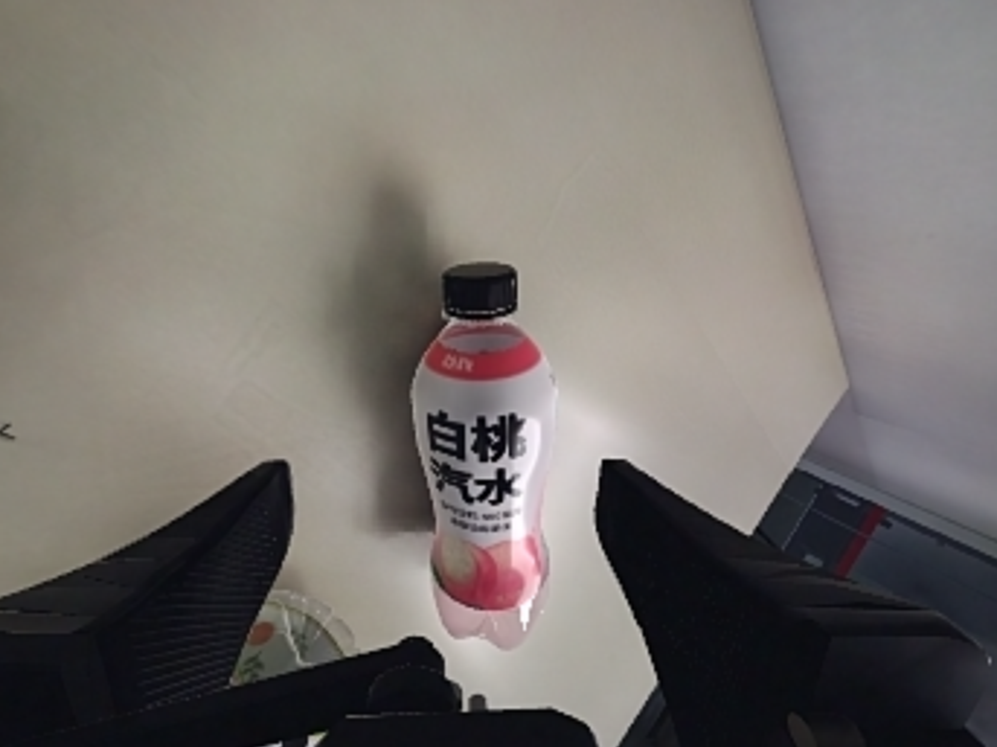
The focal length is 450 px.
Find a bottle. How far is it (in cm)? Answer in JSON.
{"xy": [472, 434], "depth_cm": 17.9}
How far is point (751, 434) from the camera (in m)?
0.482
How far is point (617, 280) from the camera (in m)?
0.287
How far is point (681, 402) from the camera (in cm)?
38.0
